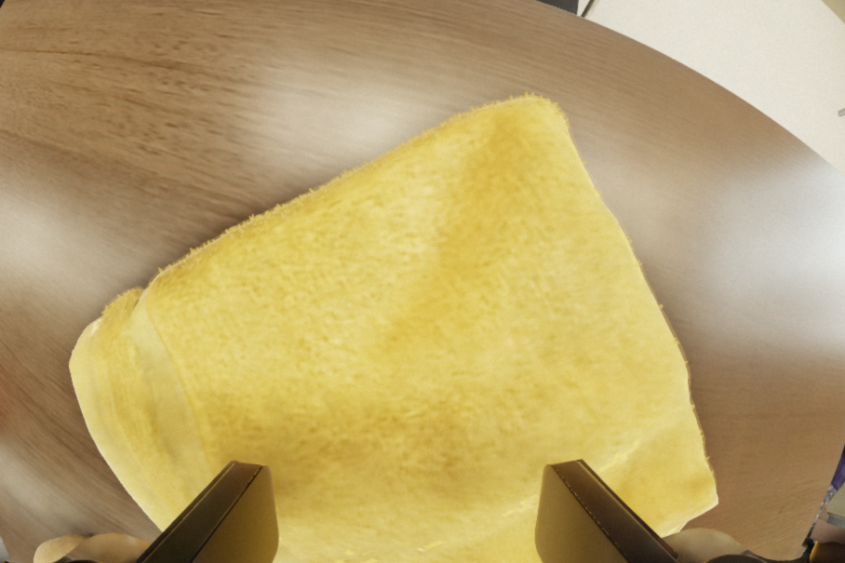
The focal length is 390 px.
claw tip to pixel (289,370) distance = 1.9 inches
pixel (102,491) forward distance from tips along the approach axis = 1.8 inches
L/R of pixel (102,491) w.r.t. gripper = left
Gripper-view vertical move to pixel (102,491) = down
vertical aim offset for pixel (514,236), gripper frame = 2.1 inches up
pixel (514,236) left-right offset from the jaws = 1.0 inches right
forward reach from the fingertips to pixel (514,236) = 0.8 inches
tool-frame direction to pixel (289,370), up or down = up
